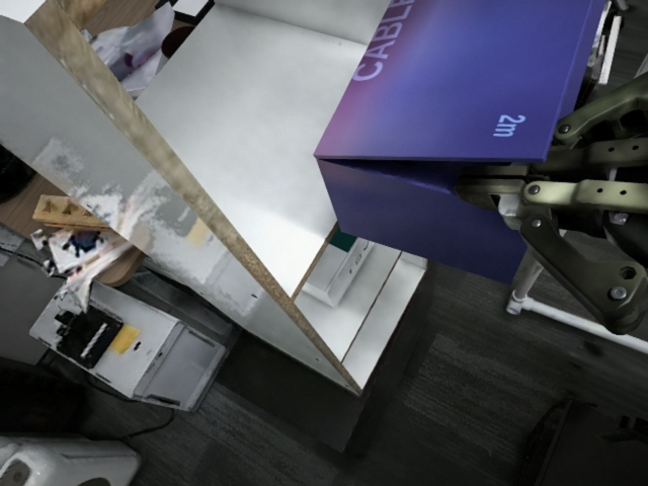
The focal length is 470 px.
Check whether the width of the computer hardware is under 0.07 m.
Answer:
No
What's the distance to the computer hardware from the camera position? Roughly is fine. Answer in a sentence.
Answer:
It's 1.2 m away.
